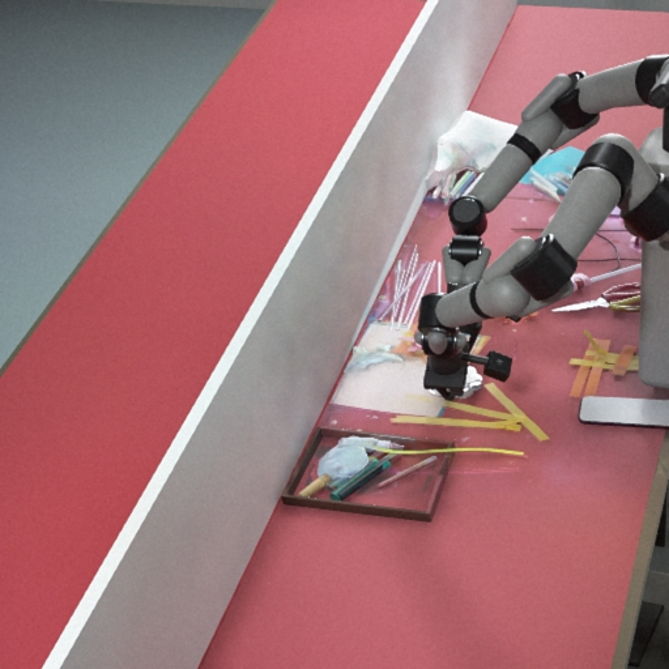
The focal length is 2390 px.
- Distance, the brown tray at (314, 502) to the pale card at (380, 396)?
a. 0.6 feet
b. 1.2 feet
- b.
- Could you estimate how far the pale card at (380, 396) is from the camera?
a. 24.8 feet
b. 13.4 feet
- b.
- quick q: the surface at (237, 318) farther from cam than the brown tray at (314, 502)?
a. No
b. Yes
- b.
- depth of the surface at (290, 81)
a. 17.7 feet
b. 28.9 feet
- a.
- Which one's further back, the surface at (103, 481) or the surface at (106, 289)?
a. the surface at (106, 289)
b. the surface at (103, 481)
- a.
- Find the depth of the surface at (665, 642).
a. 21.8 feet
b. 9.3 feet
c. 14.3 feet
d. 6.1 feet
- c.
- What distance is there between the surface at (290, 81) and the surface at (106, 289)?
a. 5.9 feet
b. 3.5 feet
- b.
